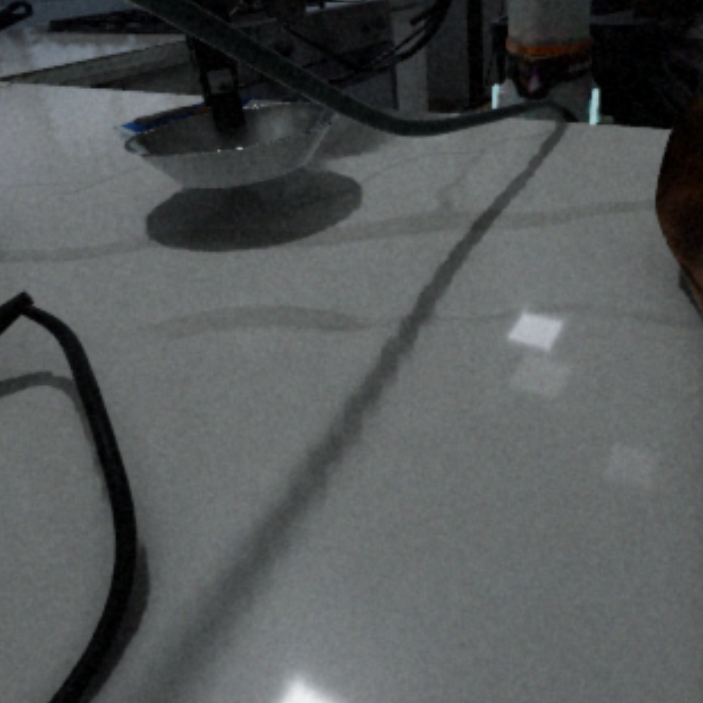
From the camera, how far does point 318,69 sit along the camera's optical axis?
5.046 feet

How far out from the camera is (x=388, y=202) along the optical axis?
366mm

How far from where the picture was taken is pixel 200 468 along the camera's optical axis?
0.672ft

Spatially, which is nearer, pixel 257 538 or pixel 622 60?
pixel 257 538

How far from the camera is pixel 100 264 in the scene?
1.103 ft

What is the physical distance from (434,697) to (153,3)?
182 millimetres

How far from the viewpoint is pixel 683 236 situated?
25.4 cm

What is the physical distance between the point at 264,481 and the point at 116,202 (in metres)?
0.29

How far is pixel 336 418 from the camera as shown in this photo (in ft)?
0.71

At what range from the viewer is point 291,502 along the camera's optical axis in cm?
18.9

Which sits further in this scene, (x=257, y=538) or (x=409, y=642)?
(x=257, y=538)

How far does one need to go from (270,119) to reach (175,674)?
36.1 centimetres

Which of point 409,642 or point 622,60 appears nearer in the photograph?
point 409,642

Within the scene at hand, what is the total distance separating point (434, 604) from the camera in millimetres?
159

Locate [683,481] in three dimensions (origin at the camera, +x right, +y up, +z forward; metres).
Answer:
(0.097, -0.034, 0.176)

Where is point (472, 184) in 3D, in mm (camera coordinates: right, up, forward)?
(82, 115, 376)

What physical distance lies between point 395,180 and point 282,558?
28.7cm
